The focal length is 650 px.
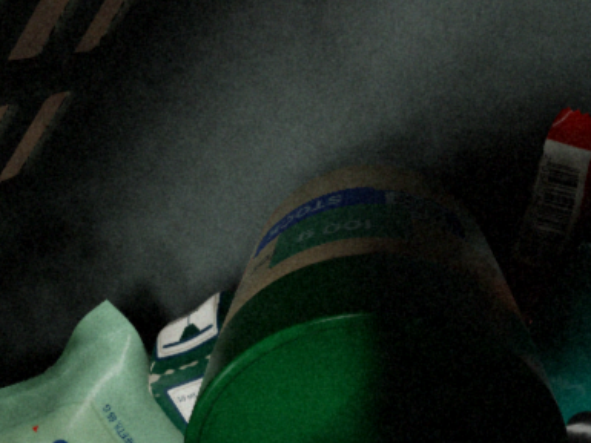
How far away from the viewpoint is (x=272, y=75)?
0.17 metres

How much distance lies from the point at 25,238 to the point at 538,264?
138mm

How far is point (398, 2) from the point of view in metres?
0.16

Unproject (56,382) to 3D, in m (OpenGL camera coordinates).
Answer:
(-0.065, -0.045, -0.182)

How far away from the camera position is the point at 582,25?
0.16 m

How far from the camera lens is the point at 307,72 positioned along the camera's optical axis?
0.17 metres

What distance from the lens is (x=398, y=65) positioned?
16.6cm

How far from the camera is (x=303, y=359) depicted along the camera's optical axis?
0.327 feet

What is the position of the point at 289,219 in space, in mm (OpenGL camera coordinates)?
(-1, 0, -148)

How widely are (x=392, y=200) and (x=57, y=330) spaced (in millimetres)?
118

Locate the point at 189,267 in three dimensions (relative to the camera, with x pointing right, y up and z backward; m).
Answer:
(-0.030, -0.014, -0.191)

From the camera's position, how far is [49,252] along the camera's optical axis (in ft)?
0.63

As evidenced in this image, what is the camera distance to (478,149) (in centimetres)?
17.1

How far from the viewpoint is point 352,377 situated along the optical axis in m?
0.10
